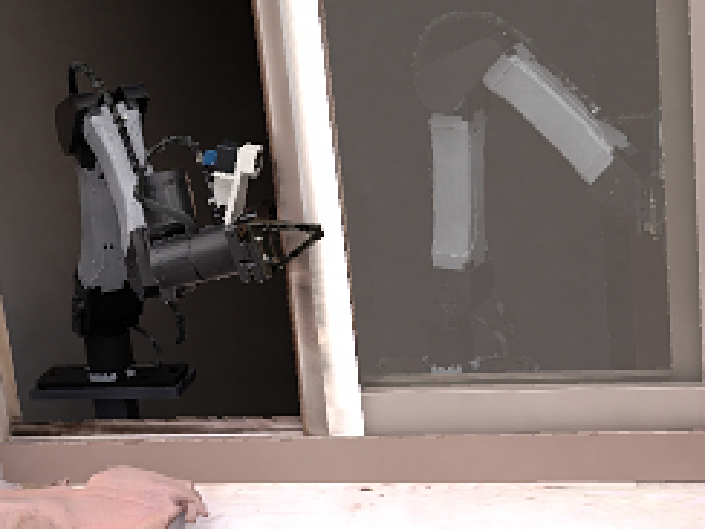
Q1. Let me know the depth of the window track seen at (391, 458). (Unit: centimetres) Answer in JSON.
A1. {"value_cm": 187}

Q2. Which one is farther, camera-wise: point (85, 247) or point (527, 515)? Answer in JSON.
A2. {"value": "point (85, 247)"}

Q3. Can you estimate how far the sliding window sash seen at (541, 232) is from the window track seen at (391, 458)? (Unit: centimetres) Answer in JSON.
A3. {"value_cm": 30}

Q4. Find out if the sliding window sash seen at (541, 232) is farther than 300 cm from the camera
Answer in JSON.
A4. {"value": false}

Q5. Report the depth value at the pinkish cloth seen at (67, 513). (Unit: centimetres) Answer in JSON.
A5. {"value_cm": 179}

